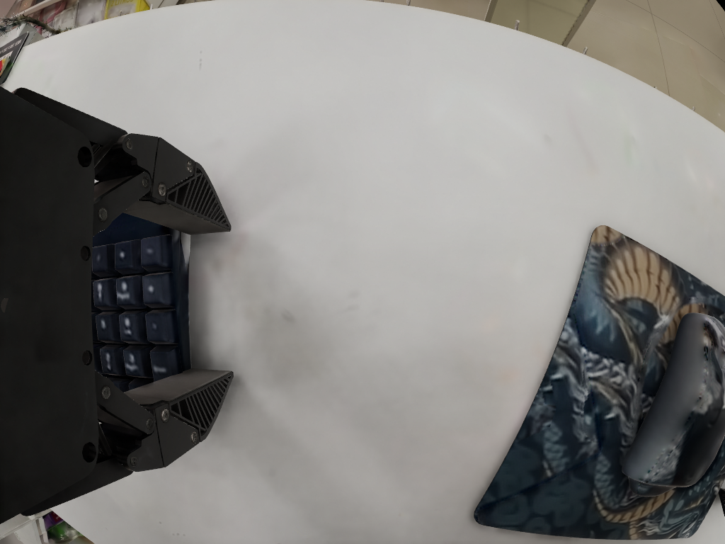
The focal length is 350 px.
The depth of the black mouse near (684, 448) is 12.2cm.
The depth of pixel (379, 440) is 17.1cm.
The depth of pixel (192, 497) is 17.6cm.
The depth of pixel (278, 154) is 18.6cm.
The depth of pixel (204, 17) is 20.0cm.
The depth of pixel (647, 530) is 14.6cm.
